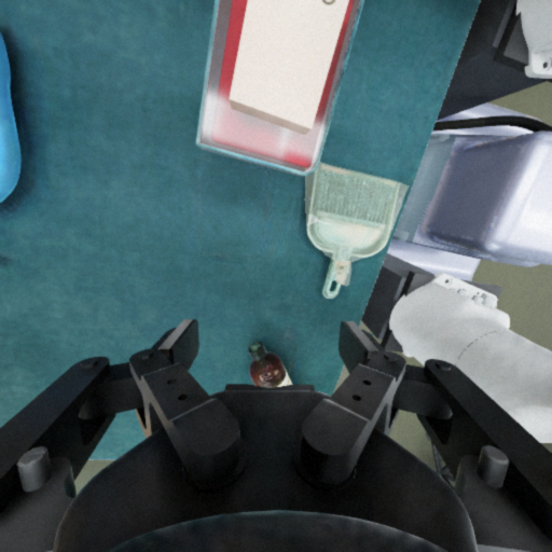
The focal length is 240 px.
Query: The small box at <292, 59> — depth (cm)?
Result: around 13.8 centimetres
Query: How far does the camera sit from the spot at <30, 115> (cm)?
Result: around 30.9 centimetres
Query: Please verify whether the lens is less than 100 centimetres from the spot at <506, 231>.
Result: yes
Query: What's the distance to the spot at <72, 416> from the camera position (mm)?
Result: around 72 millimetres
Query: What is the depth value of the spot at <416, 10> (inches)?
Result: around 12.6 inches
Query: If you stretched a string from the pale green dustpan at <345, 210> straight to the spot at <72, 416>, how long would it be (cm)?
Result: around 37.2 centimetres
